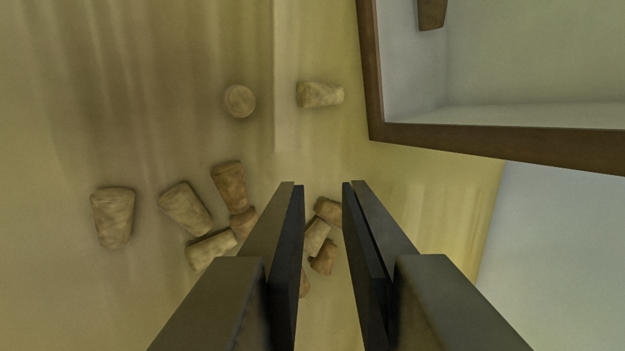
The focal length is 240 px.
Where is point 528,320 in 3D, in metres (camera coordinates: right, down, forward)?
(0.262, 0.176, 0.287)

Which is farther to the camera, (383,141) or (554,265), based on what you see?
(554,265)

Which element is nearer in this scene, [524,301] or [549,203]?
[549,203]

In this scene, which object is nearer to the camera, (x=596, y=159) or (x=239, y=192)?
(x=596, y=159)

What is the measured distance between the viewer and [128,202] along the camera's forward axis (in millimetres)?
153

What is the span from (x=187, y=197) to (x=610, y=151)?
0.209 metres

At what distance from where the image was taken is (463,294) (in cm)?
2.5

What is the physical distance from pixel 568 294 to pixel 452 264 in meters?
0.362

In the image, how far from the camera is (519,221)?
0.286m

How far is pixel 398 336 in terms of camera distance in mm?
31

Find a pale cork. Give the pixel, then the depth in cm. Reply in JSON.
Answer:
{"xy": [209, 249], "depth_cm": 17.9}

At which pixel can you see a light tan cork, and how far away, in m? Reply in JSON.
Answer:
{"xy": [240, 96], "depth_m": 0.140}

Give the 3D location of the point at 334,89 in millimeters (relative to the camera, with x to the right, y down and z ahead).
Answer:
(16, -65, 181)

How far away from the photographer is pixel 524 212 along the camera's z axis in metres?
0.281

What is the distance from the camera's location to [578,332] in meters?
0.250

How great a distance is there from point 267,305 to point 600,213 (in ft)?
1.135

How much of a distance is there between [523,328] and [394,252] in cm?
39.6

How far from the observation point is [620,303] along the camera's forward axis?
0.733ft

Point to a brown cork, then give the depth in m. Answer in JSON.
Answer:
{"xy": [233, 194], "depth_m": 0.171}

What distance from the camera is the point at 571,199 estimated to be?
24.5 cm
